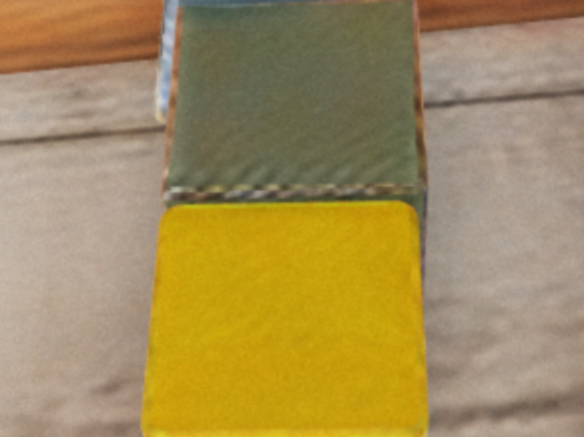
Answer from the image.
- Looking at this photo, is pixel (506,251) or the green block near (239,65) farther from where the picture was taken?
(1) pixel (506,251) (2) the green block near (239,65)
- 1
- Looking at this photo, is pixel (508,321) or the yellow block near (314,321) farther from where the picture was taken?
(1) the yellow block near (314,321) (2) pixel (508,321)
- 2
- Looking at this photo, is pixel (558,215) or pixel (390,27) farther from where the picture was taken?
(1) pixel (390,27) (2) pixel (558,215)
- 2
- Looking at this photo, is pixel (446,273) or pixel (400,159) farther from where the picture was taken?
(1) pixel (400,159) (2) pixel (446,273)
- 2
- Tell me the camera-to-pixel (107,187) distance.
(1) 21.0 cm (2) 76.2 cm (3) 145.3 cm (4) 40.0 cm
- 1
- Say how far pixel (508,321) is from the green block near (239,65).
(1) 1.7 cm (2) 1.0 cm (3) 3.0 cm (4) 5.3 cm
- 4
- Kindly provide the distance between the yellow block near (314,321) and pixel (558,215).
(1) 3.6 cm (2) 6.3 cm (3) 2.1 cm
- 2
